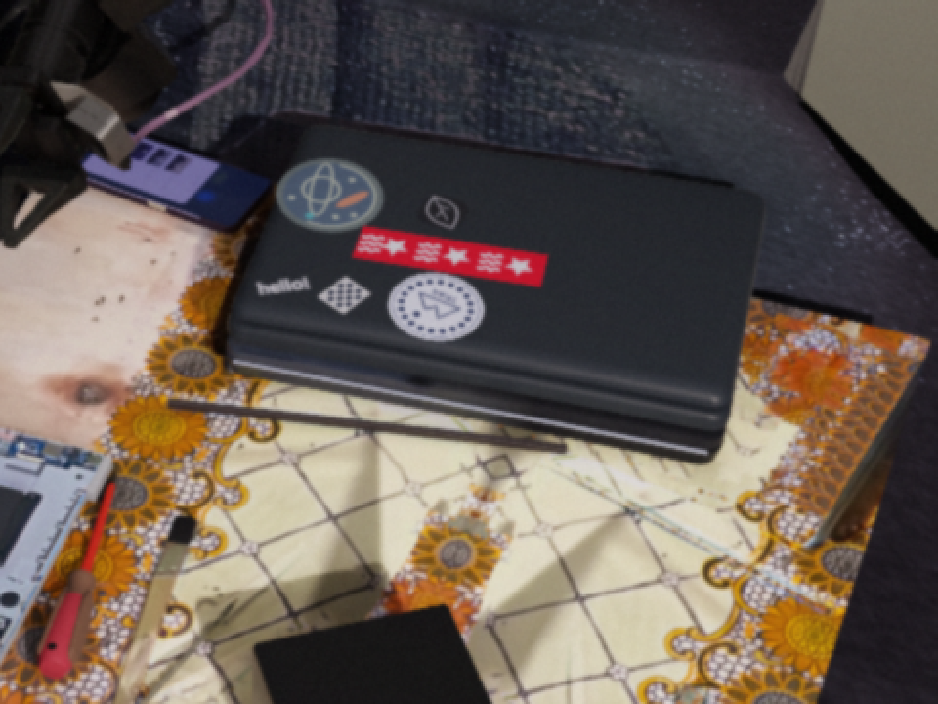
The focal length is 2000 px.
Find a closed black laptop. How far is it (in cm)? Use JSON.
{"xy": [567, 276], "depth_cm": 152.0}
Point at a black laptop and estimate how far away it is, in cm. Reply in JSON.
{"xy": [309, 370], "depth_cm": 151.1}
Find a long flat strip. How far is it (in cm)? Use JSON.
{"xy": [161, 575], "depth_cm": 139.8}
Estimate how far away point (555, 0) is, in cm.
166.6
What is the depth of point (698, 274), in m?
1.519
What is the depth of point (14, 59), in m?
1.530
